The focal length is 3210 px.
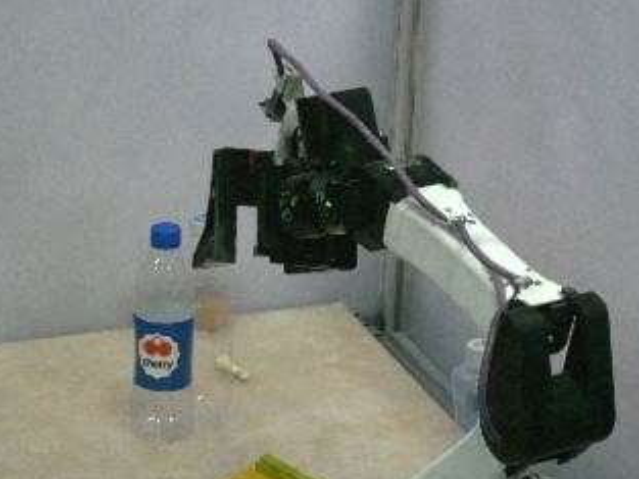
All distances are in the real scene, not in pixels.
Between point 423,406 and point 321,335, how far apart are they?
203mm

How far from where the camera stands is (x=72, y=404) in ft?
10.833

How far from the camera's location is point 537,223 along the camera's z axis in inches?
127.04

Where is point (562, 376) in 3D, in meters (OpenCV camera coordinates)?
(0.193, 0.109, 2.560)

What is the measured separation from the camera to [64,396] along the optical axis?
3319 millimetres

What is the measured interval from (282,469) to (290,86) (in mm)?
476

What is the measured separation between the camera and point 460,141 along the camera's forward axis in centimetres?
338.9

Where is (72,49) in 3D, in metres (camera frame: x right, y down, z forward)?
(-0.256, -0.197, 3.340)

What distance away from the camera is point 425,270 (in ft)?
8.631

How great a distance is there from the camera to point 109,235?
11.273 ft

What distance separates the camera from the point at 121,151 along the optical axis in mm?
3404

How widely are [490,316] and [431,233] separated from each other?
0.324 feet

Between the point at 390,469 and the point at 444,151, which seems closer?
the point at 390,469

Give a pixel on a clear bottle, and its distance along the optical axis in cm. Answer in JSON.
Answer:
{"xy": [158, 329], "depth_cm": 315.9}

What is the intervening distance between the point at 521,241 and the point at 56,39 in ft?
1.723

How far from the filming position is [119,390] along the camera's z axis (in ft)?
10.951
